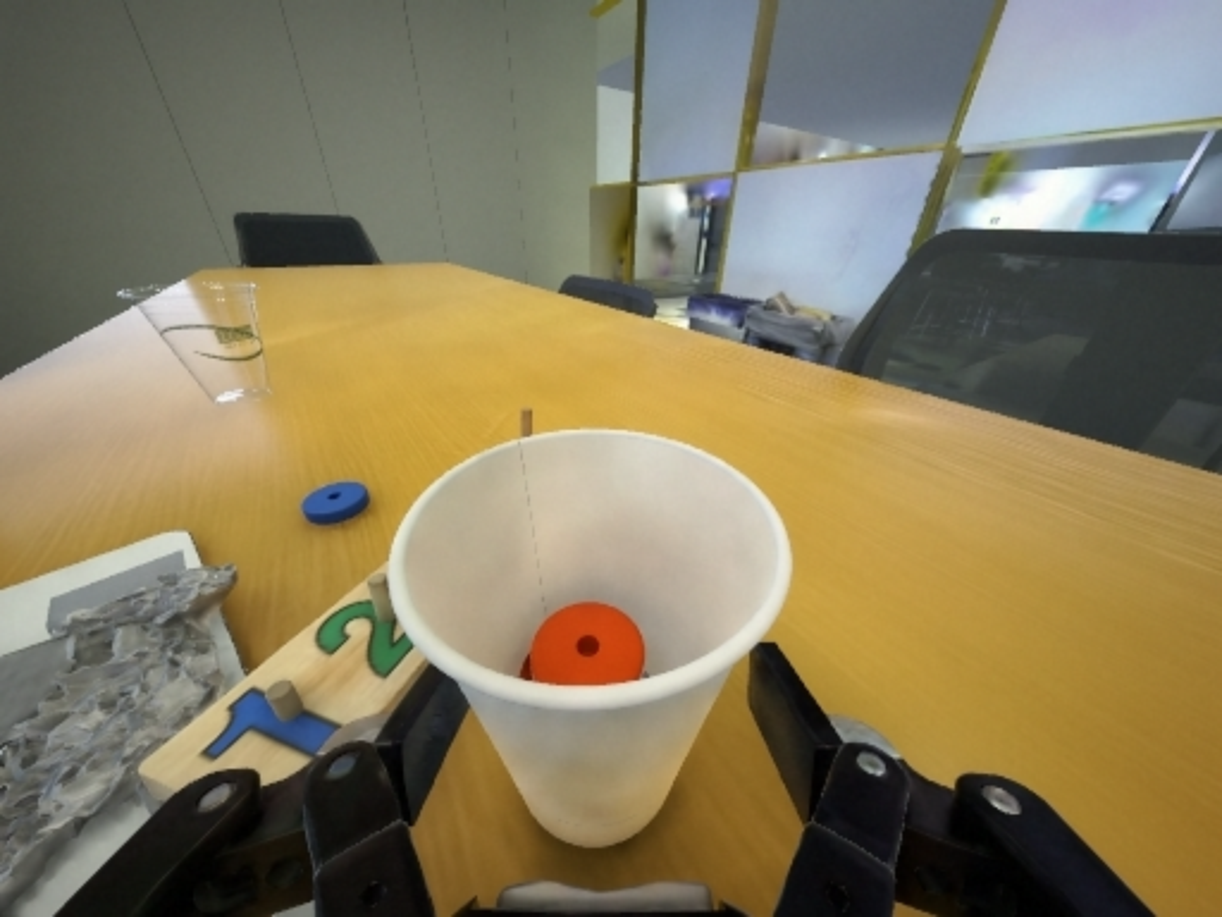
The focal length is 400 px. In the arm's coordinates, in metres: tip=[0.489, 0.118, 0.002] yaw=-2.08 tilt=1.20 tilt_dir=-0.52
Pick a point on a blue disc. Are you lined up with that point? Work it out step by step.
Blue disc: at (344, 505)
Going straight down, the gripper lands at: (608, 657)
Offset right in the picture ≈ -0.168 m
Offset up in the picture ≈ 0.121 m
Picture right, in the arm's axes = (cos(yaw), sin(yaw)) = (cos(-2.08), sin(-2.08)) = (-0.487, -0.873)
Picture up, in the arm's axes = (-sin(yaw), cos(yaw)) = (0.873, -0.487)
Move = offset right · picture right + offset up · picture up = -0.168 · (-0.487, -0.873) + 0.121 · (0.873, -0.487) = (0.187, 0.088) m
Target = tip + move = (0.489, 0.118) + (0.187, 0.088) = (0.676, 0.206) m
Length of the move = √(0.187² + 0.088²) = 0.207 m
Lined up (within 0.02 m)? 0.207 ≥ 0.02, so no
